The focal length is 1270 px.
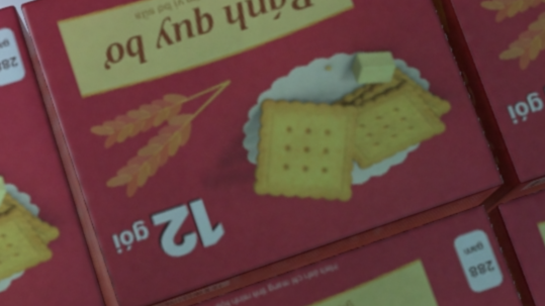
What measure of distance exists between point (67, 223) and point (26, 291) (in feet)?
0.069

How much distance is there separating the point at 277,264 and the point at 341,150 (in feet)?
0.115

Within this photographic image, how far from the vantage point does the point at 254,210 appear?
34.1 centimetres

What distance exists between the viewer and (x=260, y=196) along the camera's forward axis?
1.120ft

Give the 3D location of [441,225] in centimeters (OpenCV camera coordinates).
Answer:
(4.5, 2.0, 34.3)

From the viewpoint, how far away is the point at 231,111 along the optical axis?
1.132ft

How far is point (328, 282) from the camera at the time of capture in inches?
13.32

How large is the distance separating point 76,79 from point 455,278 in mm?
115

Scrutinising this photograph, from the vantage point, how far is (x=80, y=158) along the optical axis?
34.2 centimetres

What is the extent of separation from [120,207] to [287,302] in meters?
0.051

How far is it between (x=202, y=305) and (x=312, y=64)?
0.237 feet

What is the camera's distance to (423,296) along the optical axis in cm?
33.9

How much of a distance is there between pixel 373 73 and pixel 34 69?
94 millimetres

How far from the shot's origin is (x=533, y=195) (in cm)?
34.6

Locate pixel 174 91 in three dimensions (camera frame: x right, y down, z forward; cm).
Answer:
(-2.7, -1.7, 34.5)

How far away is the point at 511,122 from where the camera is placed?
347 millimetres

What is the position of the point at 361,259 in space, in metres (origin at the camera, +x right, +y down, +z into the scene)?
(0.024, 0.028, 0.340)

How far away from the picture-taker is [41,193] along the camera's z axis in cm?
34.2
